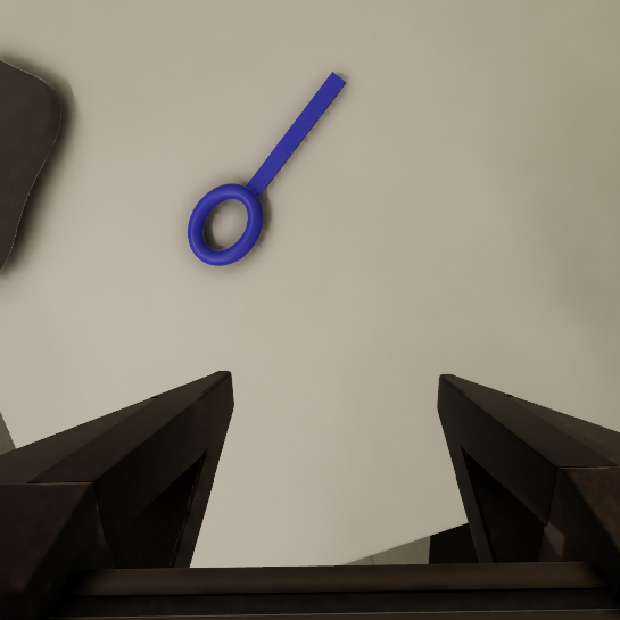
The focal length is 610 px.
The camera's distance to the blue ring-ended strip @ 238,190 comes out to 11.7 inches.
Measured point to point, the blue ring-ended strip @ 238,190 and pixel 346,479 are 6.0 inches apart.
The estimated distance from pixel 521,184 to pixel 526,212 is 0.5 inches.
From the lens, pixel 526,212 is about 10.8 inches away.
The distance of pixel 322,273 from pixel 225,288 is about 2.0 inches.
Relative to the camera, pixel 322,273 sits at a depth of 11.8 inches.
